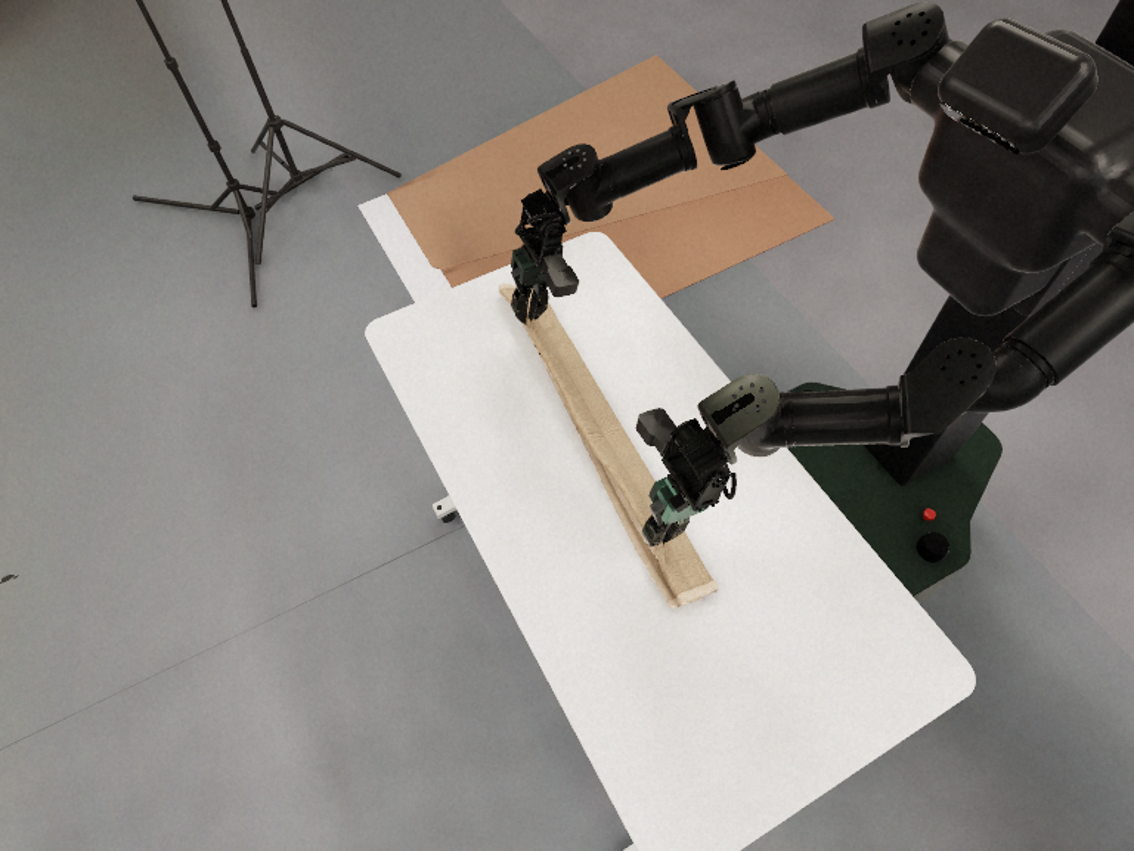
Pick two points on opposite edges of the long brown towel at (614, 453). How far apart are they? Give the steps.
True size ≈ 8.6 cm
Opposite edges: (594, 466), (633, 443)
Size in pixels = √((633 - 594)² + (466 - 443)²) = 45 px
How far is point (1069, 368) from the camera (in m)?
0.930
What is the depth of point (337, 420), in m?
2.447
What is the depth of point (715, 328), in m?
2.592
